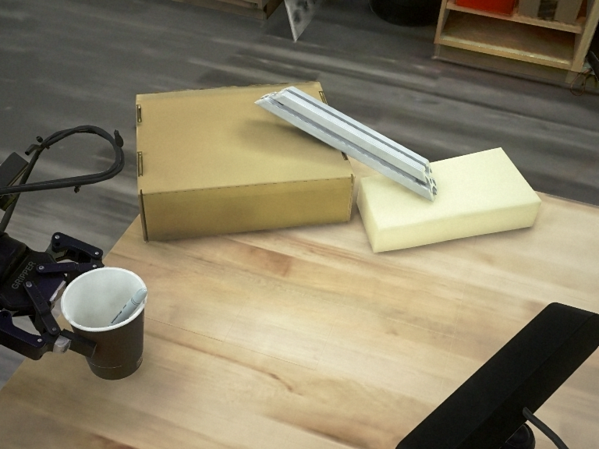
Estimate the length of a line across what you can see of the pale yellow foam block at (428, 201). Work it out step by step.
Physical size ≈ 25.9 cm
Endpoints: (360, 214), (528, 184)
Apparent size = √((528 − 360)² + (214 − 184)²) = 171 px
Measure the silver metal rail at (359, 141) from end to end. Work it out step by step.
Physical size ≈ 28.1 cm
Endpoints: (270, 92), (437, 184)
Apparent size = √((437 − 270)² + (184 − 92)²) = 191 px
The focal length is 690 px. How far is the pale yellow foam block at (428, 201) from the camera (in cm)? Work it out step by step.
Depth = focal length × physical size ÷ apparent size = 690 × 25.9 ÷ 171 = 104.5 cm
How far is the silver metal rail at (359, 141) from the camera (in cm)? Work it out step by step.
Depth = focal length × physical size ÷ apparent size = 690 × 28.1 ÷ 191 = 101.5 cm
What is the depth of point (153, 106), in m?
1.084
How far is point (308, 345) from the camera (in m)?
0.868
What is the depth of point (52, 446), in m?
0.752
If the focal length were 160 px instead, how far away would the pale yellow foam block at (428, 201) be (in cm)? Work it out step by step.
Depth = focal length × physical size ÷ apparent size = 160 × 25.9 ÷ 171 = 24.2 cm
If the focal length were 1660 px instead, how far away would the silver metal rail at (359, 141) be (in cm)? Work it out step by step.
Depth = focal length × physical size ÷ apparent size = 1660 × 28.1 ÷ 191 = 244.2 cm
